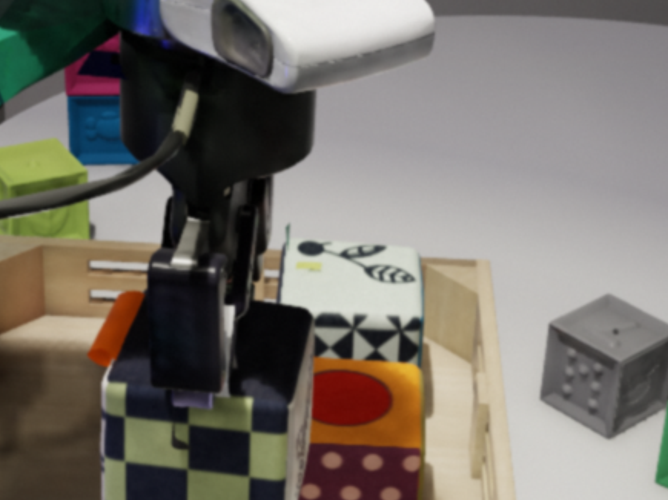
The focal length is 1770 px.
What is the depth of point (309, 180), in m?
1.253
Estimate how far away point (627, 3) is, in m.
1.666
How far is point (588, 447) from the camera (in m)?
0.991
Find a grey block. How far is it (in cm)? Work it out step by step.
Location: (610, 358)
Edges: (578, 421), (636, 308)
Size in pixels = sqrt((636 - 578)^2 + (421 - 308)^2) = 127 px
True size ≈ 7.4 cm
Distance from the camera = focal length * true size / size in pixels = 1770 * 7.4 / 127 = 103.1 cm
